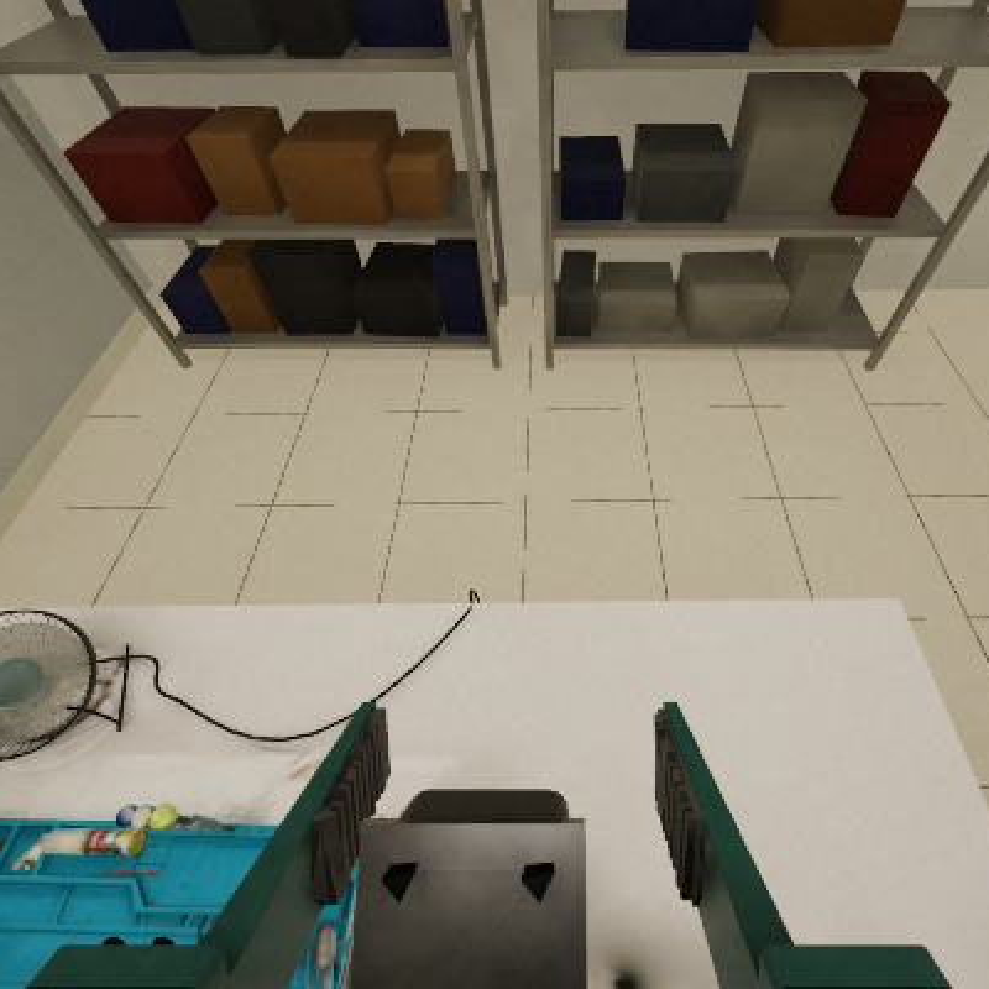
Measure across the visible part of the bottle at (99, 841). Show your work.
Real span ≈ 9.0 cm
Opposite edges: (45, 841), (143, 841)
Span in the image = 143 - 45 = 98 px
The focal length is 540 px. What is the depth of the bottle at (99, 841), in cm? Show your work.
Distance from the camera = focal length * real span / span in the image = 540 * 9.0 / 98 = 49.6 cm
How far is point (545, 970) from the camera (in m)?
0.06
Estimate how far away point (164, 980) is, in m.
0.08
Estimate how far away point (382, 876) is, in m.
0.06
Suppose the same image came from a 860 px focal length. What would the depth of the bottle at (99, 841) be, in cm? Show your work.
Distance from the camera = focal length * real span / span in the image = 860 * 9.0 / 98 = 79.0 cm
